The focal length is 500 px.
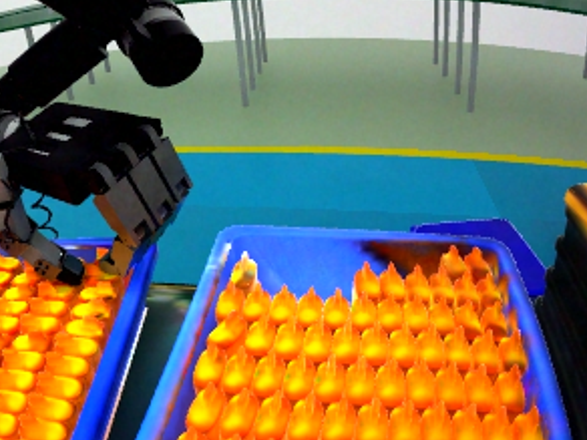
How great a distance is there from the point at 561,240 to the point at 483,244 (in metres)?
0.088

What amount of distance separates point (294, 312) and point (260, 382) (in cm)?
8.7

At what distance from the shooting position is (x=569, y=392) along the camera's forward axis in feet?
1.303

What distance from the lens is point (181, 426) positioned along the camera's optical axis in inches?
14.06

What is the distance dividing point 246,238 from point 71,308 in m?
0.198

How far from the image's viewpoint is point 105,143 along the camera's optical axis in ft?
1.309

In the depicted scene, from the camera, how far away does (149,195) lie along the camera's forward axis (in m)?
0.415

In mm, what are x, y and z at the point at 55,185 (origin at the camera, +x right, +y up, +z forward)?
(-201, 31, 391)

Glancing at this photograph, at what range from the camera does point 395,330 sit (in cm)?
42.1

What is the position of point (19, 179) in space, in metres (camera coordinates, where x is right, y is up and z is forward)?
(-0.254, 0.041, 0.416)

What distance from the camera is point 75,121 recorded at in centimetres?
45.2

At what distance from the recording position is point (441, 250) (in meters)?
0.521

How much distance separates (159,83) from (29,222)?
8.01 inches

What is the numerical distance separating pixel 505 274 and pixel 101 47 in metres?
0.519

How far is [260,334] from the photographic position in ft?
1.342

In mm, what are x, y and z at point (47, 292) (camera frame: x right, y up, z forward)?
(-241, -72, 447)

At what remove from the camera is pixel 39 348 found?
38.8 centimetres
